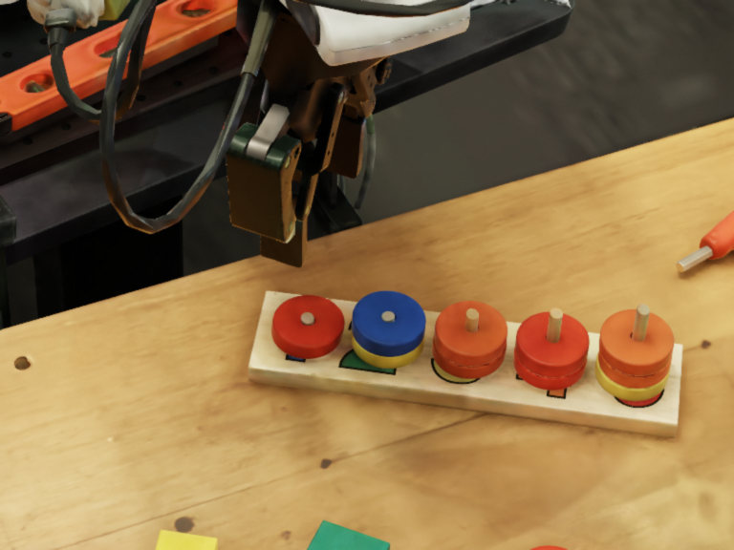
Straight-line distance, the red disc @ 323,331 to the yellow disc @ 646,391?
Options: 16.3 centimeters | 9.0 centimeters
16.3 centimeters
For my depth test, please say which of pixel 6,127 and the red disc @ 323,331 is the farther object.
Options: the red disc @ 323,331 | pixel 6,127
pixel 6,127
Taking 60 centimeters as the threshold, is the orange disc @ 650,360 beyond it from the camera?
Options: No | Yes
Yes
Estimate depth: the yellow disc @ 646,391.
Options: 56.8 centimeters | 116.6 centimeters
116.6 centimeters
